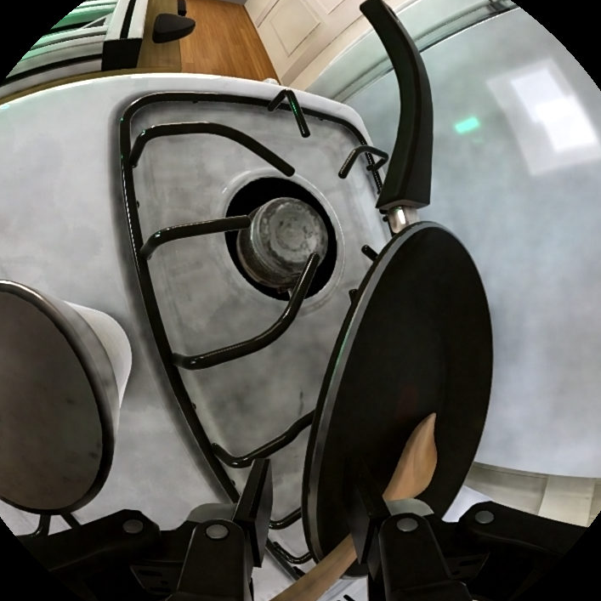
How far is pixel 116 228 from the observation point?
4.08 inches

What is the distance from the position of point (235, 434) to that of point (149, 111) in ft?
0.769

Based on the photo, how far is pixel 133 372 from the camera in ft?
0.340

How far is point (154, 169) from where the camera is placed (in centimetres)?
13.6

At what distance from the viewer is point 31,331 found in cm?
2.4

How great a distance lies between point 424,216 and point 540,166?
0.173 m

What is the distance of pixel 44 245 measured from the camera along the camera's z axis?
3.10 inches

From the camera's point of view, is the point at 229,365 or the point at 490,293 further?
the point at 490,293

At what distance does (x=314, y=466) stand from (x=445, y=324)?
20.6 cm

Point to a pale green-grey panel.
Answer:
(412, 36)

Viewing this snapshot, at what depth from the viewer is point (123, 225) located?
0.109 m

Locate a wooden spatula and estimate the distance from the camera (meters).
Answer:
[320,582], 0.056 meters

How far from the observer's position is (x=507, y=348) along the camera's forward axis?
0.247 m

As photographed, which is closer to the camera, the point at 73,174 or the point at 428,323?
the point at 73,174

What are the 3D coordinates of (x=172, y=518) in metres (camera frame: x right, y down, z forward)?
(-0.076, 0.132, 0.099)

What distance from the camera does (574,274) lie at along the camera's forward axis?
159 mm

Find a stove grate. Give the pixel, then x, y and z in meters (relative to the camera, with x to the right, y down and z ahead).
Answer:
(273,334), at (-0.013, 0.016, 0.118)

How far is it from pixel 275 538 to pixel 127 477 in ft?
0.473

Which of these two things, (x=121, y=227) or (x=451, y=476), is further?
(x=451, y=476)

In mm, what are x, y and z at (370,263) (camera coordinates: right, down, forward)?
(70, -37, 248)
